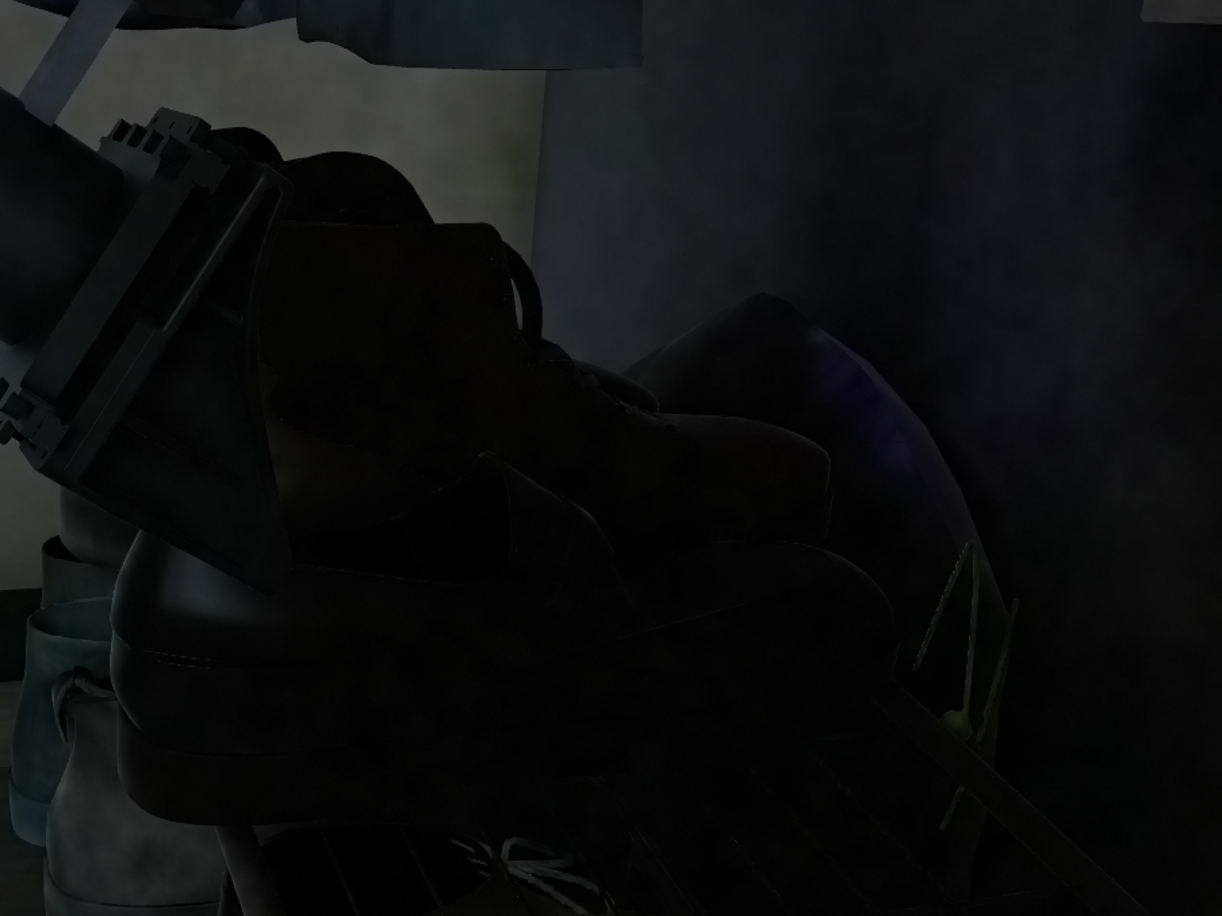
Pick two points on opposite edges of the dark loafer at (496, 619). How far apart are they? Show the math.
Real size ~ 11.5 cm
Opposite edges: (474, 461), (519, 780)
Size in the image = sqrt((519 - 474)**2 + (780 - 461)**2) = 322 px
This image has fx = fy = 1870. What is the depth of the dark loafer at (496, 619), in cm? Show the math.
Depth = focal length * real size / size in the image = 1870 * 11.5 / 322 = 66.8 cm
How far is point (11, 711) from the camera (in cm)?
176.3
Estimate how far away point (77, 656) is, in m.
1.01
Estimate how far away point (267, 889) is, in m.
0.60
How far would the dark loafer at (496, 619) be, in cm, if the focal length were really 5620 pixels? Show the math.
Depth = focal length * real size / size in the image = 5620 * 11.5 / 322 = 200.7 cm
